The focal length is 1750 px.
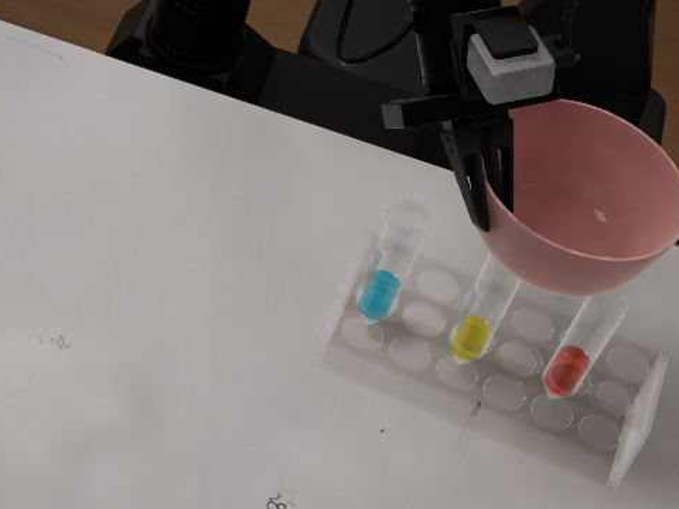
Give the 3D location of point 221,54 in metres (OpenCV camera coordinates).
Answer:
(-0.104, -0.177, 1.545)

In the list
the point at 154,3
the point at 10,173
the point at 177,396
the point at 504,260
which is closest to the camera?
the point at 504,260

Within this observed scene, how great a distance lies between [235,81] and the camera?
1.580m

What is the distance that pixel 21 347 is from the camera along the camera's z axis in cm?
121.9

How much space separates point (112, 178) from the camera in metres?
1.354

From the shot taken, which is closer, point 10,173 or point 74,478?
point 74,478

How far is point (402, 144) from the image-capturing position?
1.615 metres

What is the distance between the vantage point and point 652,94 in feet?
7.744

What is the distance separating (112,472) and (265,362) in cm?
15.4

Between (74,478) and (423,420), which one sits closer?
(74,478)

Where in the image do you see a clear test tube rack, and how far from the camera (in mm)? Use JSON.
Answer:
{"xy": [596, 413], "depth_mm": 1214}

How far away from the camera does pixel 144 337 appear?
1.253m

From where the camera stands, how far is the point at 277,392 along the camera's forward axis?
4.094 feet

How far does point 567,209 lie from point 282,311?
23.0cm

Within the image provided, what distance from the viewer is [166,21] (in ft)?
5.006

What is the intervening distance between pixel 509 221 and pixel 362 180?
0.329 meters

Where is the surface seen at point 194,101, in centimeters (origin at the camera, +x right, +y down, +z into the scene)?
(-11.9, -12.6, 144.0)

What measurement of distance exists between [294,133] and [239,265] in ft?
0.539
